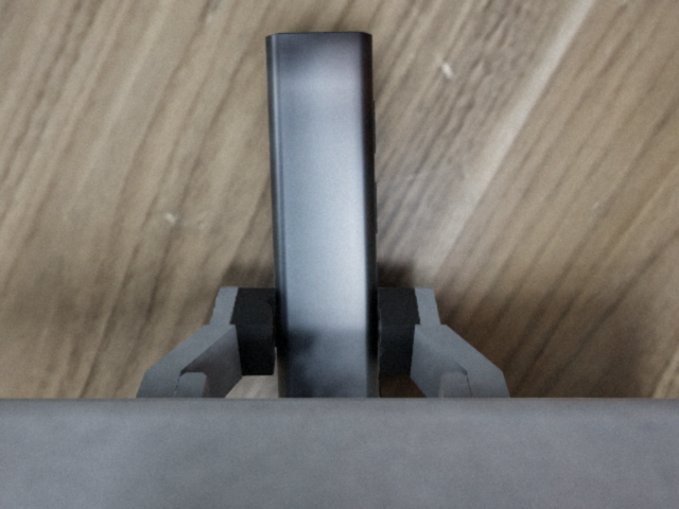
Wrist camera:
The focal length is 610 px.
1. Measure the straight-line distance from the grey usb adapter at 320,321 to the spot at 70,0.
a. 23.4 cm b. 5.9 cm c. 11.7 cm
c
2. Looking at this photo, is the spot at 89,504 or the grey usb adapter at 320,321 farther from where the picture was taken?
a. the grey usb adapter at 320,321 b. the spot at 89,504
a
3. Depth of the spot at 596,40 from the viewer?
a. 17.8 cm b. 8.1 cm c. 3.7 cm d. 38.7 cm
a
4. Compute the depth of the spot at 154,486 in camera coordinates.
a. 6.0 cm b. 10.0 cm
b
5. Tell which is farther away: the spot at 70,0 or the spot at 555,477.
a. the spot at 555,477 b. the spot at 70,0
b
6. Along the viewing direction, how far away is the spot at 303,498?
a. 5.6 cm b. 9.8 cm c. 3.2 cm
b
7. What depth would a depth sensor at the camera report for the spot at 285,449?
a. 10.6 cm b. 38.6 cm c. 73.5 cm d. 20.2 cm
a
